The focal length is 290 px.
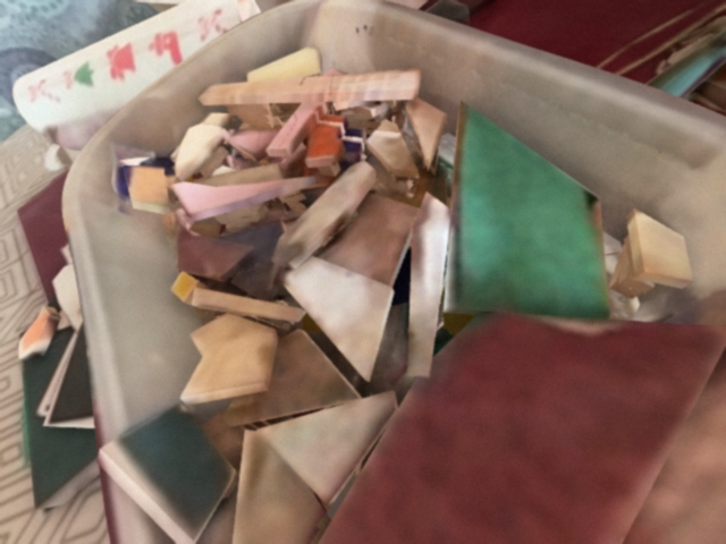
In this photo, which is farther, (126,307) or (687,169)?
(126,307)

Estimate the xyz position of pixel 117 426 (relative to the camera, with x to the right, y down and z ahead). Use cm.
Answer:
(-7.5, 4.7, 9.0)

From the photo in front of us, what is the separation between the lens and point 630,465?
0.060m

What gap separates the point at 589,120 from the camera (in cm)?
9.9

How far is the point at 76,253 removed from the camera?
13.4 centimetres

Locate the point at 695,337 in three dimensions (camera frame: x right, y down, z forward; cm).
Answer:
(7.7, 1.5, 6.8)

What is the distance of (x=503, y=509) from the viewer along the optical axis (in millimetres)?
63

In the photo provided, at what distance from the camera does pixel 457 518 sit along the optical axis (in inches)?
2.57

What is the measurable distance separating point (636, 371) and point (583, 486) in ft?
0.095

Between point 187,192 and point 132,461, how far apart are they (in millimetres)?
128

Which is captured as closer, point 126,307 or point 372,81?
point 126,307

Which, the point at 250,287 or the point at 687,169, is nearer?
the point at 687,169

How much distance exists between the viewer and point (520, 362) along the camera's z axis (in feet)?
0.260

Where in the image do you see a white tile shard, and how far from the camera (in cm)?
[363,306], 10.8 cm

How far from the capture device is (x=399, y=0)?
0.227 metres

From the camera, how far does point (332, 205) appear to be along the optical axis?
0.412 ft

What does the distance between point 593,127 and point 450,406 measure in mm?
102

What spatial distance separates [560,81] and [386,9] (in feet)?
0.327
